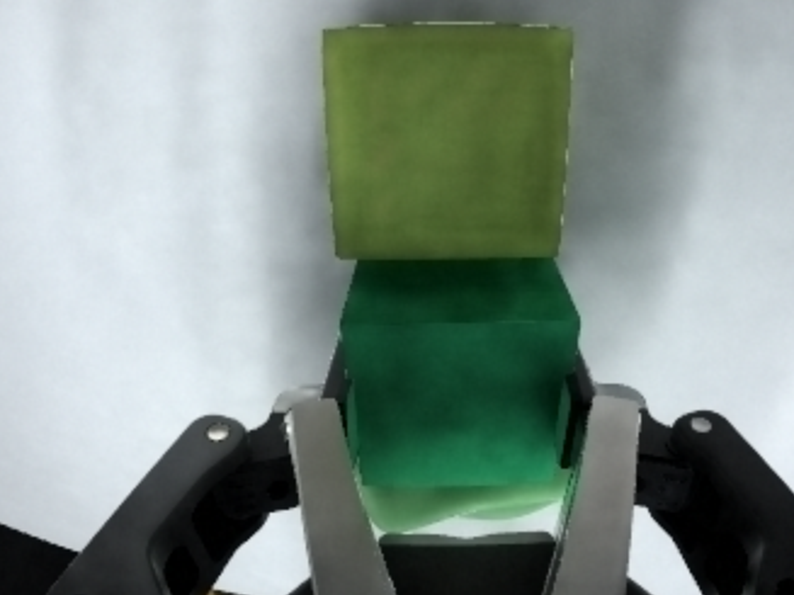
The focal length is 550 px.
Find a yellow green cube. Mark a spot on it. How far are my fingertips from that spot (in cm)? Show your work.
Where the fingertips would meet: pixel (456, 343), depth: about 15.8 cm
Yellow green cube: pixel (494, 144), depth: about 11.9 cm
Forward = object depth - fingertip depth = 11.9 - 15.8 = -3.9 cm
Right of the fingertips: about 0.7 cm
Down from the fingertips: about -4.9 cm
Distance = sqrt(forward^2 + right^2 + down^2) = sqrt((-3.9)^2 + 0.7^2 + (-4.9)^2) = 6.3 cm
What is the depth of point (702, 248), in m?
0.188
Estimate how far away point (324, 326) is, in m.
0.203
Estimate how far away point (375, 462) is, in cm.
13.7
